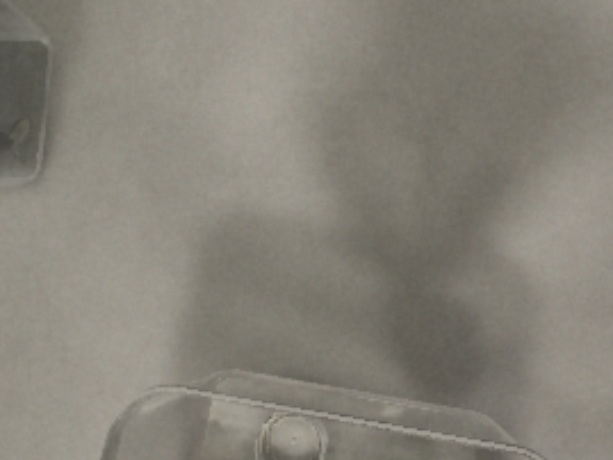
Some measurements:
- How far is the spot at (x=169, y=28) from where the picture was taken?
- 0.23 m
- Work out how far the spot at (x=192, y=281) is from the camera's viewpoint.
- 0.22 m
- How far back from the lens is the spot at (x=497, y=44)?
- 0.18 m
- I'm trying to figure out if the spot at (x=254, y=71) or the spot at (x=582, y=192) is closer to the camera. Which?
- the spot at (x=582, y=192)
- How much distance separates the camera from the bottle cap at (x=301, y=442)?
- 0.20 m
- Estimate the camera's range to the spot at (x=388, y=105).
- 0.20 m
